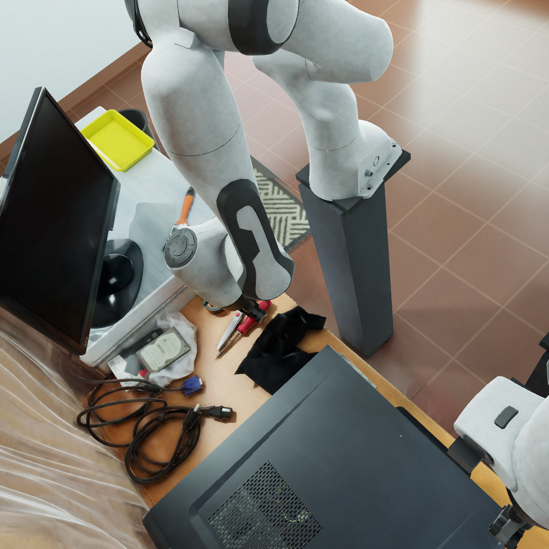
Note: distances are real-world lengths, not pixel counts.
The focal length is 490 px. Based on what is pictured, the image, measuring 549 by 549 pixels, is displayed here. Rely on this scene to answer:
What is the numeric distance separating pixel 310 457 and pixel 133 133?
1.027 metres

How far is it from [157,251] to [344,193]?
17.62 inches

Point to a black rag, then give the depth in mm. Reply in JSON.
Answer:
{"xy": [284, 361], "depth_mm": 1017}

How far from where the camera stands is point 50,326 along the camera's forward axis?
855 mm

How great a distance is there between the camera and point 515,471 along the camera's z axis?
14.99 inches

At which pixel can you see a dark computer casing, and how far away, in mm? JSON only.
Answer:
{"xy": [346, 453], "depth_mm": 748}

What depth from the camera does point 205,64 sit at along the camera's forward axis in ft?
1.823

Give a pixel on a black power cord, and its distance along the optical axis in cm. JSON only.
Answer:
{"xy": [192, 427], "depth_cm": 100.2}

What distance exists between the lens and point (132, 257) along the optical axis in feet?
3.756

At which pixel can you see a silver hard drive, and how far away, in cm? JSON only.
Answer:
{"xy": [164, 348], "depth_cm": 109.7}

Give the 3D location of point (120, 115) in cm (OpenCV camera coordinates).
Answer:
(-44.0, -45.4, 141.3)

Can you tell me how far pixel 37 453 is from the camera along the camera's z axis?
28.94 inches

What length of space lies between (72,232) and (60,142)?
187 millimetres

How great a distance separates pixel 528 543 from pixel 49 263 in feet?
3.061

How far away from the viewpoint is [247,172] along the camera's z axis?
2.180 feet

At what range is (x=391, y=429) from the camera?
29.52 inches

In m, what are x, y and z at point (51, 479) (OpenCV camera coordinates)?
(-0.291, 0.267, 0.645)

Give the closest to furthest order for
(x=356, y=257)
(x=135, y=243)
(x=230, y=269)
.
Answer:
(x=230, y=269) → (x=135, y=243) → (x=356, y=257)

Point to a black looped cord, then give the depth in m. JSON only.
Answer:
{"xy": [153, 388], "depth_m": 1.034}

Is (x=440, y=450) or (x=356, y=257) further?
(x=356, y=257)

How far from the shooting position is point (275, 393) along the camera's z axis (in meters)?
0.824

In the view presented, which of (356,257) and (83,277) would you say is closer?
(83,277)

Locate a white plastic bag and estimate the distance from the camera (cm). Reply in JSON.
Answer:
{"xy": [187, 365], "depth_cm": 108.2}
